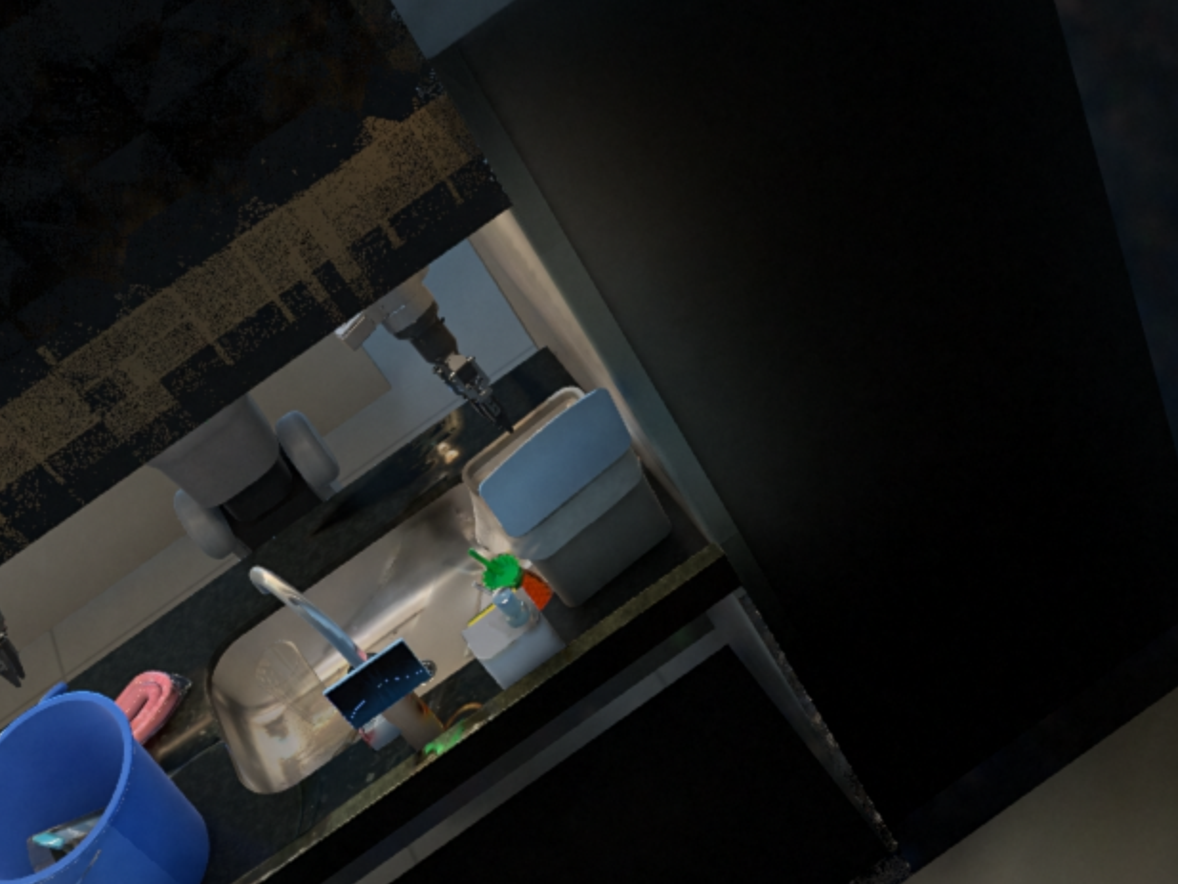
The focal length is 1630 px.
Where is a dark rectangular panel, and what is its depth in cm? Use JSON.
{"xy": [394, 663], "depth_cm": 201.9}
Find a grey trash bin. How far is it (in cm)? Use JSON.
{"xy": [581, 459], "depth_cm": 211.2}
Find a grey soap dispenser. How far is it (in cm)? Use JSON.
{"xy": [499, 655], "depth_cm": 211.5}
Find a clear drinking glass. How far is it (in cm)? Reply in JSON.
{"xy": [306, 694], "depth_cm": 250.1}
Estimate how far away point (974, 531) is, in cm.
245.0
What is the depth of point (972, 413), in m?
2.309
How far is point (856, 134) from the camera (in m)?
1.965
